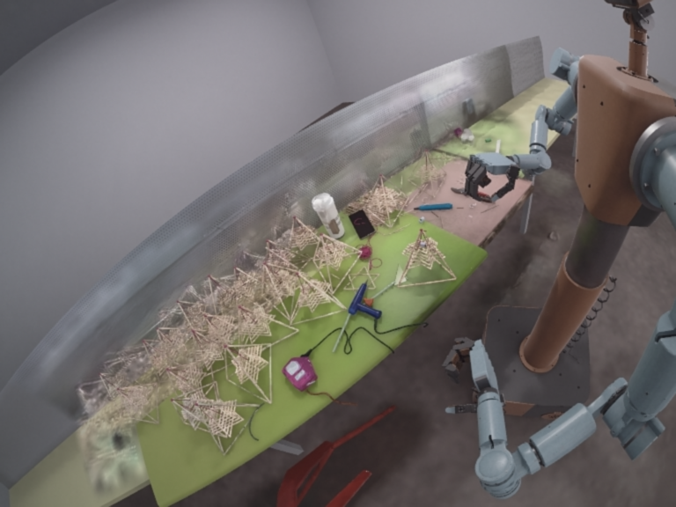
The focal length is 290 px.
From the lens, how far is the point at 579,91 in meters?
0.396

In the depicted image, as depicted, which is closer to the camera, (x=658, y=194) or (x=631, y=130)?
(x=658, y=194)

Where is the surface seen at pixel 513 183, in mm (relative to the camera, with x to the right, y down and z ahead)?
(492, -196, 701)

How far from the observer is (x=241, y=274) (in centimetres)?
107.3

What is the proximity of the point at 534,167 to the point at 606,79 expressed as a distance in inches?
20.22

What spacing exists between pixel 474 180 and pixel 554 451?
2.204ft

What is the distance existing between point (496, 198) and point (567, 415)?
2.006 feet

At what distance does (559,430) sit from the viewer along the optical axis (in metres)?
0.306

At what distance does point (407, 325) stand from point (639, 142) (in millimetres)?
727

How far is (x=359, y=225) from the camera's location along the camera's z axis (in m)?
1.185

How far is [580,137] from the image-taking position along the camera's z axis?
0.443 meters

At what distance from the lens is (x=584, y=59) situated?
1.103ft

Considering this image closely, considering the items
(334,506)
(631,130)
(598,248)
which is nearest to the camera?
(631,130)

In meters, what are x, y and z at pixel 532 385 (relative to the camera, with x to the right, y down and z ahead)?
(0.802, 0.541, 0.930)

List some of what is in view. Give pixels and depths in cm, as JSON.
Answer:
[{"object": "wooden stick pyramid", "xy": [432, 247], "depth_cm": 85.7}, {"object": "red chair", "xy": [291, 485], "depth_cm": 77.1}, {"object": "stick ornament", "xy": [296, 238], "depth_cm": 111.9}]

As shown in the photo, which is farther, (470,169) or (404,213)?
(404,213)

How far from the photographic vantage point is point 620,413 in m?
0.251

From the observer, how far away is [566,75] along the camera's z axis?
54.4 centimetres
